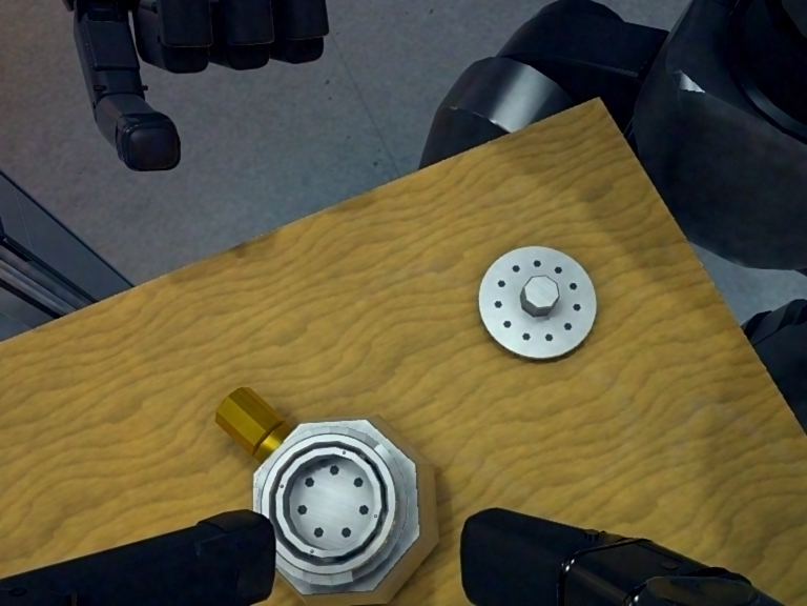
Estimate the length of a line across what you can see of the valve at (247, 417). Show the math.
True size ≈ 1.5 cm
Endpoints: (231, 436), (264, 400)
Size in pixels = √((264 − 231)² + (436 − 400)²) = 49 px
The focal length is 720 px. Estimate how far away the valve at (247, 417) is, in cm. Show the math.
Depth = focal length × true size ÷ size in pixels = 720 × 1.5 ÷ 49 = 22.0 cm
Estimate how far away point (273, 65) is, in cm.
122.4
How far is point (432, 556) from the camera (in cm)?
23.6
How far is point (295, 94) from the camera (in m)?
1.21
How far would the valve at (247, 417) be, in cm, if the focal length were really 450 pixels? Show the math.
Depth = focal length × true size ÷ size in pixels = 450 × 1.5 ÷ 49 = 13.8 cm
